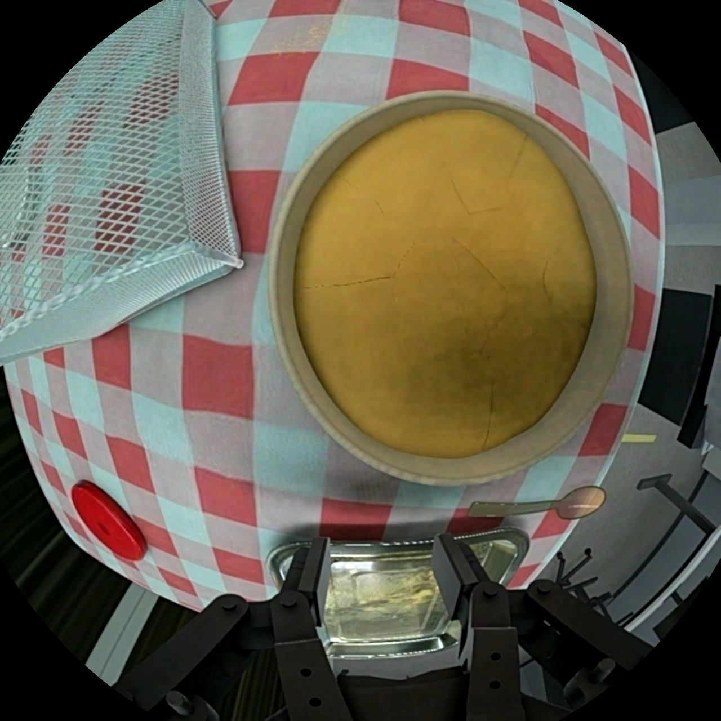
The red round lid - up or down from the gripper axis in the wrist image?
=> down
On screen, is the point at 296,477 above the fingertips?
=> yes
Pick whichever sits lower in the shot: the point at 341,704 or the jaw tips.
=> the point at 341,704
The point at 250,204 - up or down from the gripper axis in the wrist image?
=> up
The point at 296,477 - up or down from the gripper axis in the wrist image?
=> up
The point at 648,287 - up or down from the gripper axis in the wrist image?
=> up
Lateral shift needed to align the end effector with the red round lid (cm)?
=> left 24.6
